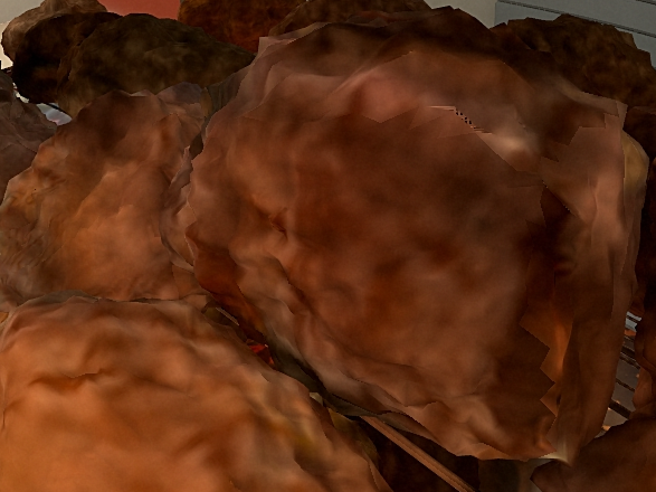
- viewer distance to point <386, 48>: 83 millimeters
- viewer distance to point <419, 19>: 87 millimeters
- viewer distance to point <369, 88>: 78 millimeters
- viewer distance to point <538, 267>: 76 millimeters
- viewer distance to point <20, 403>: 77 millimeters
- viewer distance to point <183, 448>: 73 millimeters
